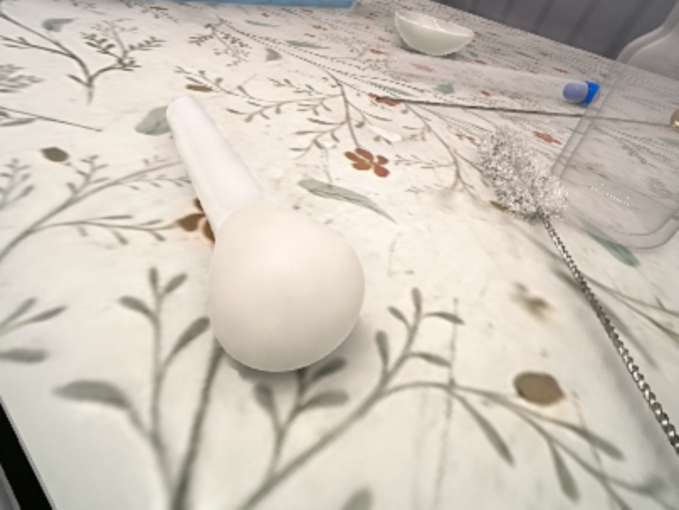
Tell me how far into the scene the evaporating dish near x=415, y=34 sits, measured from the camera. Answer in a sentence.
I'd say 287 mm.
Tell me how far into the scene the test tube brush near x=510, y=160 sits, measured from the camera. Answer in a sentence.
I'd say 147 mm.
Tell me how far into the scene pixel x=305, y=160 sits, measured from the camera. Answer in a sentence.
I'd say 135 mm.
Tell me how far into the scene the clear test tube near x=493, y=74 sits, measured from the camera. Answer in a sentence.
I'd say 251 mm.
